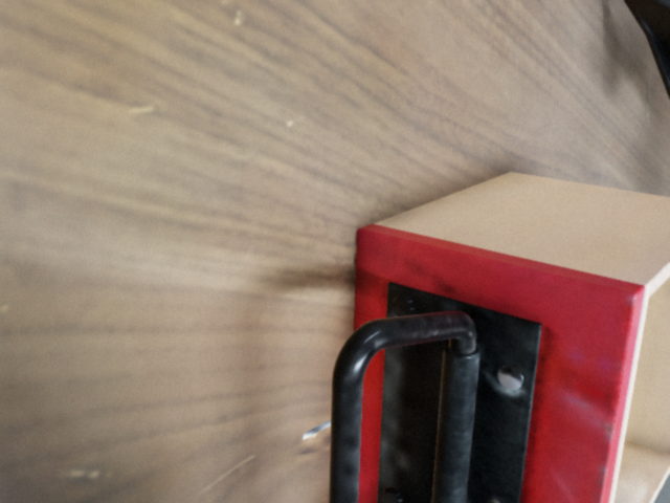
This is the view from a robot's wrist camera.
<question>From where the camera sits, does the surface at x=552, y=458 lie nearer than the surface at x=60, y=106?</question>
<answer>No.</answer>
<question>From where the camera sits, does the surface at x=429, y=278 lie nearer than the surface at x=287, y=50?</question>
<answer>No.</answer>
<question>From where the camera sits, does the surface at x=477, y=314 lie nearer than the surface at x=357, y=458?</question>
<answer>No.</answer>
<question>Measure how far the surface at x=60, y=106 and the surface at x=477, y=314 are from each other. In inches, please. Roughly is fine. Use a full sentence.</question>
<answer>From the surface at x=60, y=106 to the surface at x=477, y=314 it is 5 inches.</answer>
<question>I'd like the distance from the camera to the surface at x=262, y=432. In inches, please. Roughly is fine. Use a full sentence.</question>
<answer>Along the camera's viewing axis, the surface at x=262, y=432 is 9 inches out.</answer>
